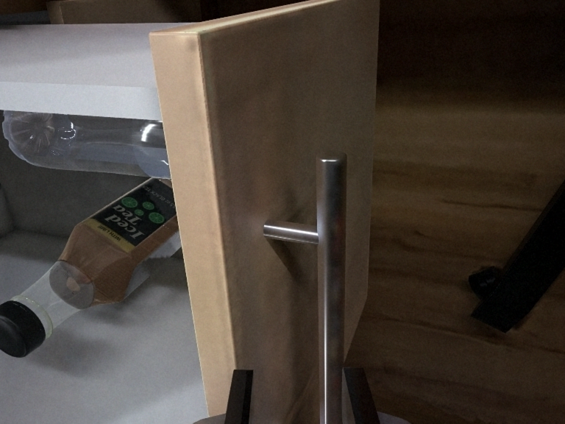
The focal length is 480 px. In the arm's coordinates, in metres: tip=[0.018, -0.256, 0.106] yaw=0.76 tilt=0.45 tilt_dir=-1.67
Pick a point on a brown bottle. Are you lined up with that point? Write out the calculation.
Brown bottle: pixel (113, 232)
Spot straight below the gripper: (330, 317)
Offset right in the picture ≈ -0.218 m
Offset up in the picture ≈ -0.061 m (as if seen from straight overhead; perspective puts the point's pixel above the landing spot)
Picture right, in the arm's axes = (cos(yaw), sin(yaw)) = (cos(0.76), sin(0.76)) = (0.725, 0.689)
Picture up, in the arm's axes = (-sin(yaw), cos(yaw)) = (-0.689, 0.725)
Move = offset right × picture right + offset up × picture up = -0.218 × (0.725, 0.689) + (-0.061) × (-0.689, 0.725) = (-0.116, -0.194) m
Goal = tip + move = (0.018, -0.256) + (-0.116, -0.194) = (-0.098, -0.450) m
Distance to move = √((-0.116)² + (-0.194)²) = 0.226 m
Lined up (within 0.02 m)? 0.226 ≥ 0.02, so no
